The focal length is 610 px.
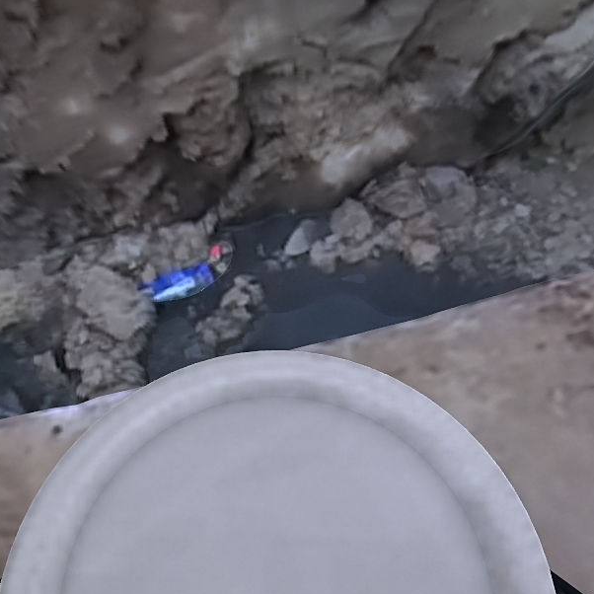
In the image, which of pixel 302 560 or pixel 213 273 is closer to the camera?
pixel 302 560

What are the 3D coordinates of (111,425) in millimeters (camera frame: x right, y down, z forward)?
(-31, 22, 101)

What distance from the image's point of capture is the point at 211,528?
0.094m

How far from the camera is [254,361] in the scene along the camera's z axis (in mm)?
109

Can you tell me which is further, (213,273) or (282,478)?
(213,273)

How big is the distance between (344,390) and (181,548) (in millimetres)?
38

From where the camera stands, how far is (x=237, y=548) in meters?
0.092

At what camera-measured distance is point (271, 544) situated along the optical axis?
3.66 inches

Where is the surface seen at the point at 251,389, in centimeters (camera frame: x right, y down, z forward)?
(-0.8, 1.7, 10.8)

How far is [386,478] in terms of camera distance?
10.0 centimetres

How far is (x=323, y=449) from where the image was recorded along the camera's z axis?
103 millimetres

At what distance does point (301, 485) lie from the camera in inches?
3.88

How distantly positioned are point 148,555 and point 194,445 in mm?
19

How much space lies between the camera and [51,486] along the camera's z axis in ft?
0.310

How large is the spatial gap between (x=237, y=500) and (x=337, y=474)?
0.056ft
